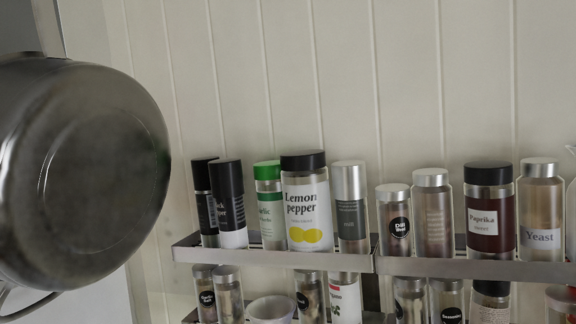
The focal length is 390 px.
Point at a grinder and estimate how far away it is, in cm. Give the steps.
Pixel: (345, 201)
Opposite edges: (335, 208), (367, 206)
Size in the image = sqrt((367 - 335)**2 + (208 - 206)**2) = 32 px
True size ~ 4.2 cm
Depth = focal length * true size / size in the image = 390 * 4.2 / 32 = 51.2 cm
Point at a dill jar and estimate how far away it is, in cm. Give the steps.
Pixel: (389, 197)
Opposite edges: (378, 221), (411, 219)
Size in the image = sqrt((411 - 378)**2 + (221 - 219)**2) = 33 px
True size ~ 4.2 cm
Depth = focal length * true size / size in the image = 390 * 4.2 / 33 = 49.6 cm
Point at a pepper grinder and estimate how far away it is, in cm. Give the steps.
Pixel: (232, 199)
Opposite edges: (224, 158), (235, 249)
Size in the image = sqrt((235 - 224)**2 + (249 - 158)**2) = 92 px
True size ~ 13.2 cm
Depth = focal length * true size / size in the image = 390 * 13.2 / 92 = 56.0 cm
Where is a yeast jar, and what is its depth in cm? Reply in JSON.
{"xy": [539, 218], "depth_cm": 44.0}
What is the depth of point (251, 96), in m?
0.612
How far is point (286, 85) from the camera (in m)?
0.589
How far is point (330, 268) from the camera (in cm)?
51.9
